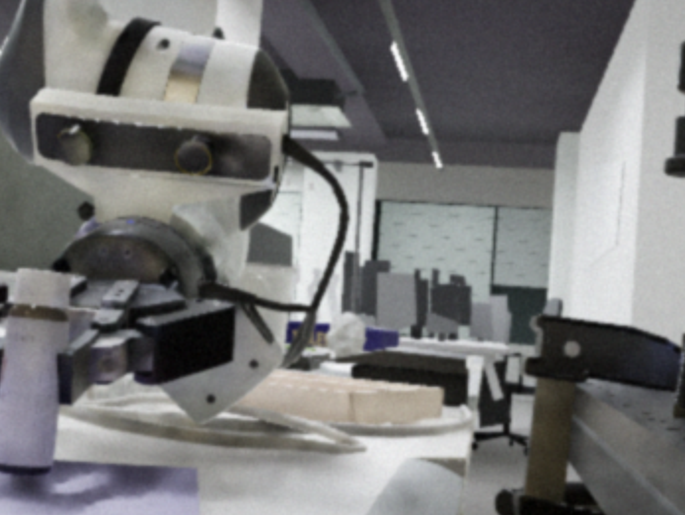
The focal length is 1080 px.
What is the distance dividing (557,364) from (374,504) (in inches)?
5.43

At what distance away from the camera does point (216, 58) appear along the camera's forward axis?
2.084 feet

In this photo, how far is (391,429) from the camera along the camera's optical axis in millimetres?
760

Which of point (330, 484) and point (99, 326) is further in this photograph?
point (330, 484)

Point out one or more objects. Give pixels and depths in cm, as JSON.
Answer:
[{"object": "dark flat box", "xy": [374, 358], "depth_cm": 114.2}, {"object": "small bottle", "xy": [18, 399], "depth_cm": 40.2}]

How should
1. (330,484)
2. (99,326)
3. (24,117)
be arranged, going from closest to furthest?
(99,326)
(330,484)
(24,117)

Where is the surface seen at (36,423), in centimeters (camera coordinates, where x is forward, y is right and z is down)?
(40.3, -11.6, 6.3)

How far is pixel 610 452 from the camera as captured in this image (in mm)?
405

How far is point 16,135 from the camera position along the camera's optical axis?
25.13 inches

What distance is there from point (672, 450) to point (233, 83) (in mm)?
400

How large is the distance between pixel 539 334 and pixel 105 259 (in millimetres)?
224

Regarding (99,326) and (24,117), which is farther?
(24,117)

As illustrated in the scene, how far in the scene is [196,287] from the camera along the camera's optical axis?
561mm

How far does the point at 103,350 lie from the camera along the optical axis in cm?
43.4

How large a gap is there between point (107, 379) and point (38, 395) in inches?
1.52

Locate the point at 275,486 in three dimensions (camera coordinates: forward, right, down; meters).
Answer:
(0.496, -0.031, 0.105)

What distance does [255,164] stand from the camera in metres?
0.56

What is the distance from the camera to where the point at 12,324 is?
16.01 inches
